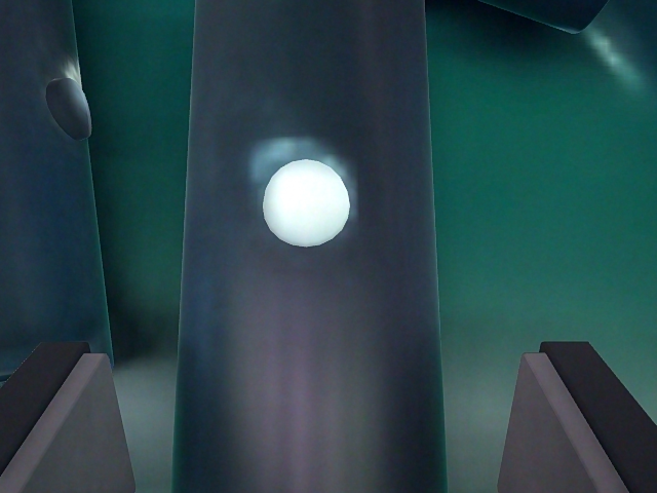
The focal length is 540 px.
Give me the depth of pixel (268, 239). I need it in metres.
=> Maybe 0.080 metres.
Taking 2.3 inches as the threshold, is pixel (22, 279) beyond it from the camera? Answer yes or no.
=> Yes
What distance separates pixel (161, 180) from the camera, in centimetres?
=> Pixel (161, 180) sits about 14.0 centimetres away.
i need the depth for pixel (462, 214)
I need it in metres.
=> I'd say 0.138 metres.
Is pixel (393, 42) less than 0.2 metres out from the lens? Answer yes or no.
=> Yes
